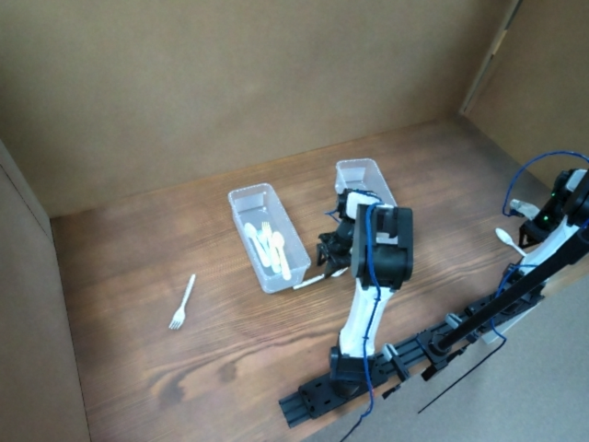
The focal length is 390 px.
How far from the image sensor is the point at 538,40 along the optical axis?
1301mm

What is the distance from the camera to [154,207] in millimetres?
1199

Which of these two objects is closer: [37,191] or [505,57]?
[37,191]

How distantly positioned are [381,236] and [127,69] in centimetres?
70.5

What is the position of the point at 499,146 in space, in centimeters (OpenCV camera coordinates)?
(81.0, -29.3, 155.2)

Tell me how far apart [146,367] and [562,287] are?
3.806 feet

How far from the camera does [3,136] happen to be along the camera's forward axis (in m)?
0.912

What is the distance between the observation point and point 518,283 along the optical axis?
68.3cm

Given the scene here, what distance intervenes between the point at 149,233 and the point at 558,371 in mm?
1837

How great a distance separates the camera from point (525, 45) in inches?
53.02

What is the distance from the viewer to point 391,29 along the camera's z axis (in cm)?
119.6

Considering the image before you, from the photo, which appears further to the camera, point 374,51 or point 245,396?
point 374,51

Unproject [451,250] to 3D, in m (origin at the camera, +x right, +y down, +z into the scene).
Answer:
(0.480, 0.089, 1.200)

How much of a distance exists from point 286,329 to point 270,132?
63.5 cm

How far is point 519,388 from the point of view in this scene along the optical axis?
66.86 inches

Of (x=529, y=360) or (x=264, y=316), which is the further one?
(x=529, y=360)

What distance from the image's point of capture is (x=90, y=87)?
2.994 feet
